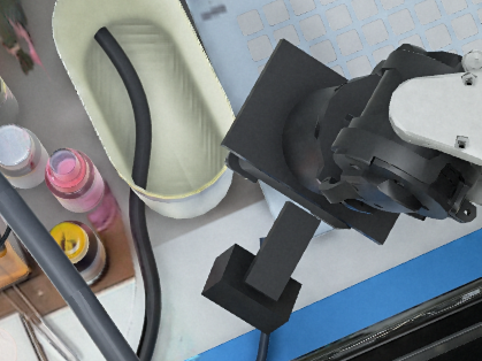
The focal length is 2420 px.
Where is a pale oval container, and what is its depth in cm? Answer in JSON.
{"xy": [170, 39], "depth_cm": 165.6}
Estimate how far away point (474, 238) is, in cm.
162.0
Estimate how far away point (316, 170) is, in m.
1.22
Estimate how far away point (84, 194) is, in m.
1.57
